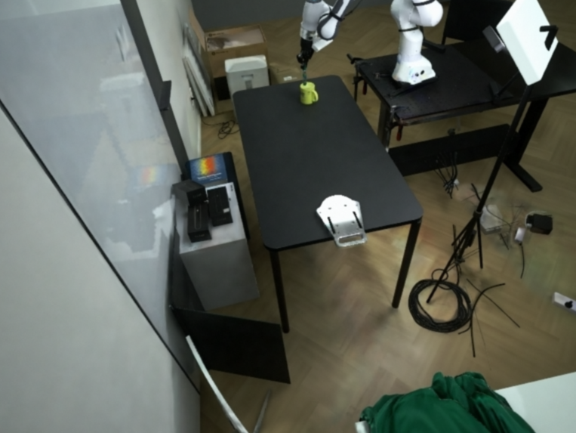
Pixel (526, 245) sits 240 centimetres from the camera.
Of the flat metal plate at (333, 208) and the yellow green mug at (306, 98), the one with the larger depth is the yellow green mug.
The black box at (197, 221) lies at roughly 188 centimetres from the camera.
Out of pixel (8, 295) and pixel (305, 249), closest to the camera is pixel (8, 295).
